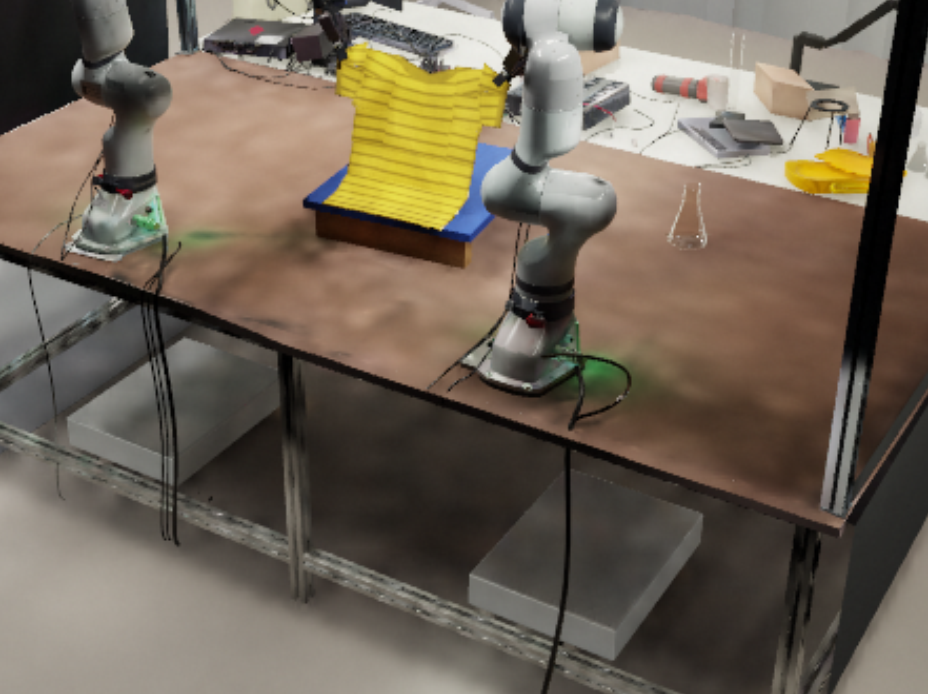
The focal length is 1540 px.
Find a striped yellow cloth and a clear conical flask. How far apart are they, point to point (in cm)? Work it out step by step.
Striped yellow cloth: pixel (432, 184), depth ≈ 342.4 cm
Clear conical flask: pixel (687, 228), depth ≈ 340.4 cm
Difference in the image plane ≈ 57.1 cm
Depth difference = 342.4 - 340.4 = 2.0 cm
Total distance = √(difference in the image plane² + depth difference²) = √(57.1² + 2.0²) = 57.1 cm
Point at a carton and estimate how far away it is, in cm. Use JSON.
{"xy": [788, 85], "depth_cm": 406.0}
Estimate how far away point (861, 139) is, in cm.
397.4
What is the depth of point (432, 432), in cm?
408.1
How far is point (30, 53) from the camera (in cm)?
406.5
